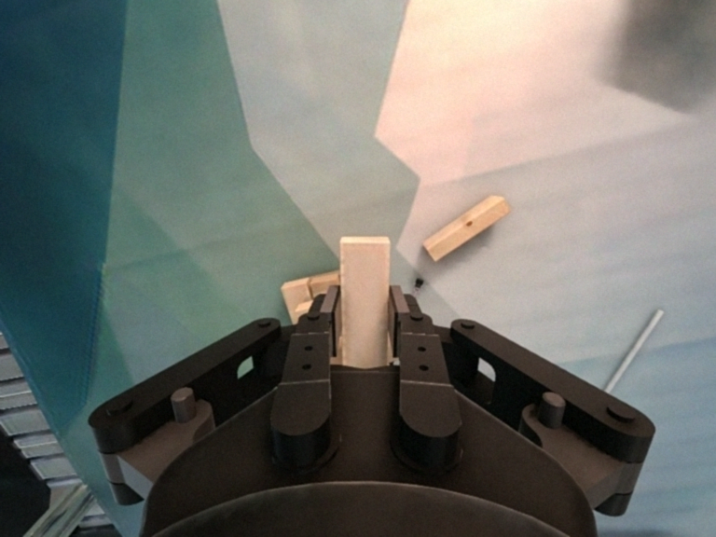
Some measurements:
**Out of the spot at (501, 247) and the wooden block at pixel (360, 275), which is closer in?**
the wooden block at pixel (360, 275)

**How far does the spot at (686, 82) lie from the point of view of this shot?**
~23.2 centimeters

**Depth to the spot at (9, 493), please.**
~41.2 centimeters

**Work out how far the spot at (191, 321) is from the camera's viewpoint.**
~31.5 centimeters

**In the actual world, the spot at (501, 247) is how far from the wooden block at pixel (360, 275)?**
~19.3 centimeters

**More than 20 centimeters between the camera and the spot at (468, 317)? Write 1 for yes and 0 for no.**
1

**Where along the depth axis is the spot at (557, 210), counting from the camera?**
~26.6 centimeters

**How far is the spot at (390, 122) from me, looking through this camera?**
~24.8 centimeters

